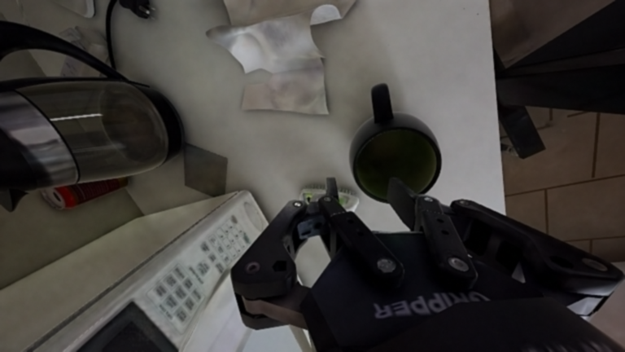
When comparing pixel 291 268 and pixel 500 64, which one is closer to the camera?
pixel 291 268

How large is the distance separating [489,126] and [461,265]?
29.0cm

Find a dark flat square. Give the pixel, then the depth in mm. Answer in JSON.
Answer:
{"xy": [201, 176], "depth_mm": 428}

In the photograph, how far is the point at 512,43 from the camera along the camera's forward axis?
0.758 metres

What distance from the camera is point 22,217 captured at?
37.3cm

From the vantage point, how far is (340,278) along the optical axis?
7.0 centimetres

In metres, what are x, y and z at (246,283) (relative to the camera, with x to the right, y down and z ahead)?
(-0.023, 0.037, 0.067)

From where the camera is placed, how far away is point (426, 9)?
23.4cm

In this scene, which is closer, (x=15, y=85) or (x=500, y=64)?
(x=15, y=85)

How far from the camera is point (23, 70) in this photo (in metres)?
0.419

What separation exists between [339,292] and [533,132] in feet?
3.501

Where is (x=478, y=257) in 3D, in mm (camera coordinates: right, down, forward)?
(91, 45, 105)

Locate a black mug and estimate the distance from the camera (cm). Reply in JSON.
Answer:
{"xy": [420, 150], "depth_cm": 27.3}

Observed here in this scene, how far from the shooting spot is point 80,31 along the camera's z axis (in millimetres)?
332

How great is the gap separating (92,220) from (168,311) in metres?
0.440

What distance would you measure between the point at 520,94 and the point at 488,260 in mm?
803

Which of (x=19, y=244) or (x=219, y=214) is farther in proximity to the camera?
(x=19, y=244)

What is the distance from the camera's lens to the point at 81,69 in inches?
14.27

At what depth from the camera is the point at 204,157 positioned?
40.5cm
